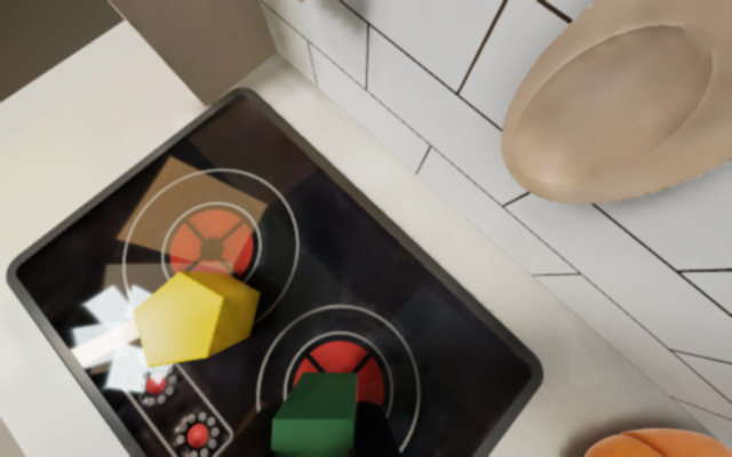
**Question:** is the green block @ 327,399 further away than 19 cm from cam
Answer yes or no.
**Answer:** no

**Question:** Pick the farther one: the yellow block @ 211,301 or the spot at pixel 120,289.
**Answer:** the spot at pixel 120,289

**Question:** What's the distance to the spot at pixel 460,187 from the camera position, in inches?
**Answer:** 5.6 in

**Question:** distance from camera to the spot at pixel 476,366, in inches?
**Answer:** 5.5 in

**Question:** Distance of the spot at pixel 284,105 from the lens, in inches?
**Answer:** 7.0 in

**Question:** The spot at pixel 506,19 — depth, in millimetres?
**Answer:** 67 mm

